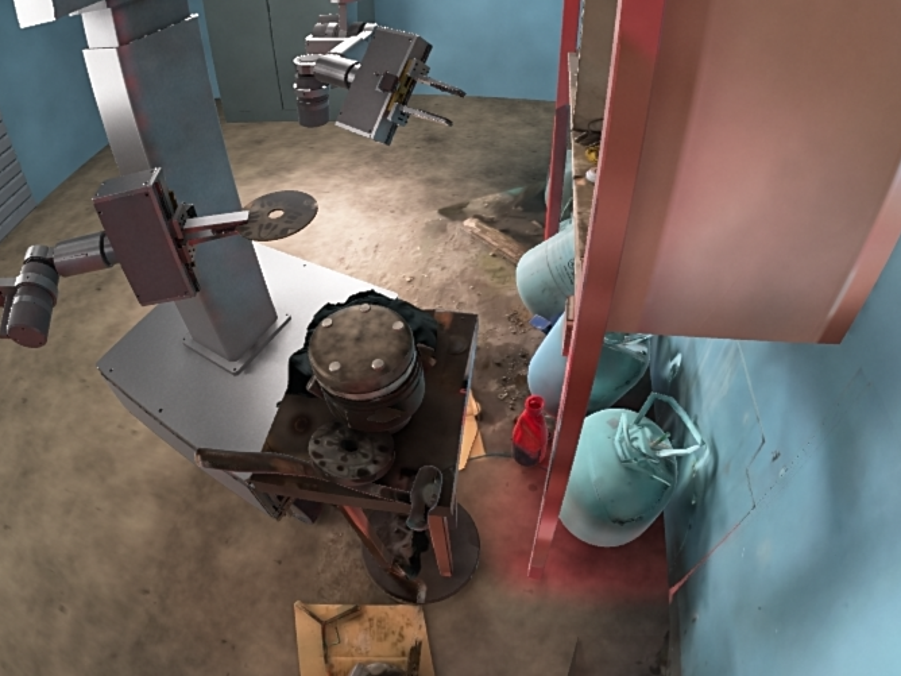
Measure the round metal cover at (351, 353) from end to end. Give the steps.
Actual size ≈ 11.6 cm
Edge pixels: (311, 364), (413, 338)
Apparent size = sqrt((413 - 311)^2 + (364 - 338)^2) = 105 px
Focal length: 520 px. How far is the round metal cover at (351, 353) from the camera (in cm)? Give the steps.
Depth = focal length * actual size / apparent size = 520 * 11.6 / 105 = 57.4 cm
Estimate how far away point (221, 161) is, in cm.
76.0
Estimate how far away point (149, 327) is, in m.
0.980
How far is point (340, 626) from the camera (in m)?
0.890
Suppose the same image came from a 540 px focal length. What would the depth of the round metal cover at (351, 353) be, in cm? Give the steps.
Depth = focal length * actual size / apparent size = 540 * 11.6 / 105 = 59.7 cm
